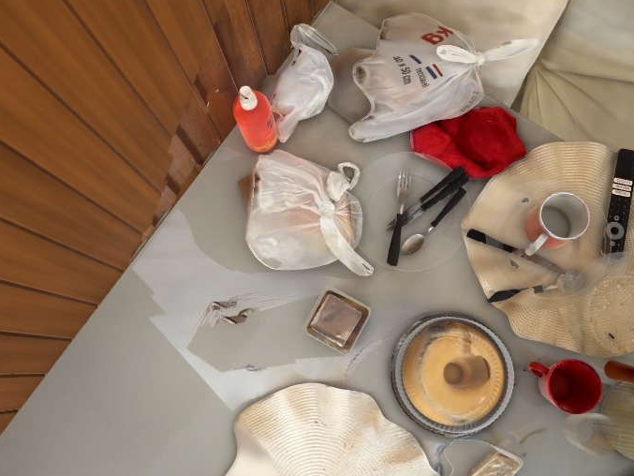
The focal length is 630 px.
the tied white plastic bag @ x=433, y=88 distance to camera (cm): 111
straight-line distance the crumpled white plastic bag @ x=302, y=84 to the tied white plastic bag @ x=433, y=88 (cm): 23
sensor-to-crumpled white plastic bag @ x=302, y=84 distance (cm): 113
the red cloth @ x=484, y=149 depth (cm): 119
distance from camera to the clear food package @ x=496, y=466 (cm): 105
point x=211, y=116 vs point x=567, y=95 farther: point x=567, y=95
